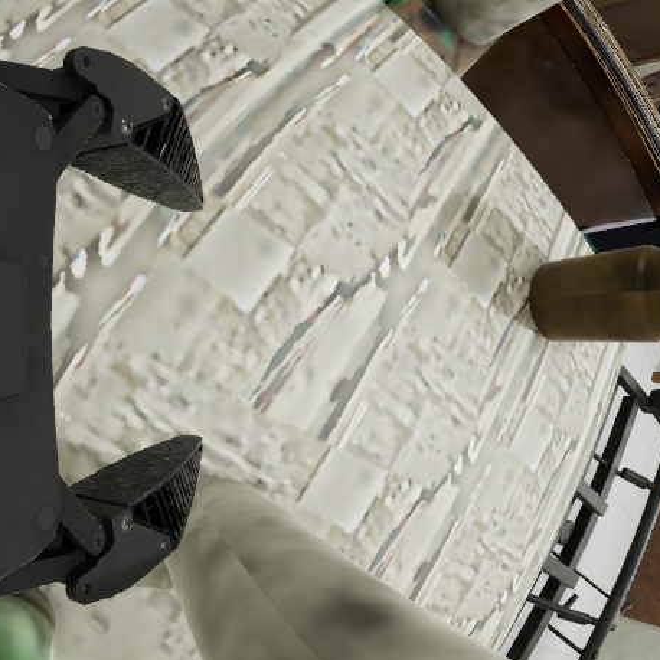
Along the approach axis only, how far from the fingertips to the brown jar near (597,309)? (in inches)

7.9 inches

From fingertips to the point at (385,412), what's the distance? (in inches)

7.3 inches

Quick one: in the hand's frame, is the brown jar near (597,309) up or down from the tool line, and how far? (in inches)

0.5 inches up

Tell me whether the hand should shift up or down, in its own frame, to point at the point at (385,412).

down

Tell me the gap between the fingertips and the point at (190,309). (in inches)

3.5 inches

